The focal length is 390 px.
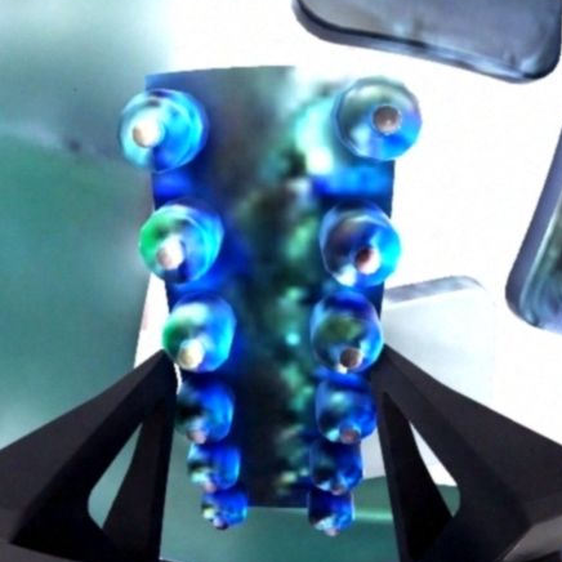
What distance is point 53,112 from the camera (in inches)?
5.96

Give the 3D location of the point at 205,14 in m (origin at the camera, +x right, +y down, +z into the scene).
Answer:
(-0.032, -0.112, 0.136)

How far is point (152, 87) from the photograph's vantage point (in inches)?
3.35

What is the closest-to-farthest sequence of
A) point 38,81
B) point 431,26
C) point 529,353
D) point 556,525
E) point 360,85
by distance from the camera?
point 556,525 → point 360,85 → point 431,26 → point 38,81 → point 529,353

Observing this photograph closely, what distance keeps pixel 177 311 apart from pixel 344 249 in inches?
1.83

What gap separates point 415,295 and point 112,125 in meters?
0.155

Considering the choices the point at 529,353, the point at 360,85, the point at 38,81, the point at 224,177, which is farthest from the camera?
the point at 529,353

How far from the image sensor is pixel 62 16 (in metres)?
0.133

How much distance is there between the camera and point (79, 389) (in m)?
0.213

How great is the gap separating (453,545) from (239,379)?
8.2 centimetres

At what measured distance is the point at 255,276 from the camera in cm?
10.6

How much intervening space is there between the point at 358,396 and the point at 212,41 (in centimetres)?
14.7

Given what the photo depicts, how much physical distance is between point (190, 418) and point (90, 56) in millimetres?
158

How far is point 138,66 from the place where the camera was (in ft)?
0.474

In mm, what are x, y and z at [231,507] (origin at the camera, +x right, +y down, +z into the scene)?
(-20, 88, 133)

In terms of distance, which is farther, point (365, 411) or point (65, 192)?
point (65, 192)

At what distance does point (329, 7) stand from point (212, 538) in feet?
1.173

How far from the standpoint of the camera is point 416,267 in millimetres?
170

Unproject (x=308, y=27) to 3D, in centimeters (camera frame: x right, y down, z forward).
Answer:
(1.0, -9.7, 12.7)

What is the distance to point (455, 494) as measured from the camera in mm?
244

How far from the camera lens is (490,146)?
5.79 inches

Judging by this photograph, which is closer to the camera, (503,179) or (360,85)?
(360,85)

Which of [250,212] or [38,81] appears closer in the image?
[250,212]
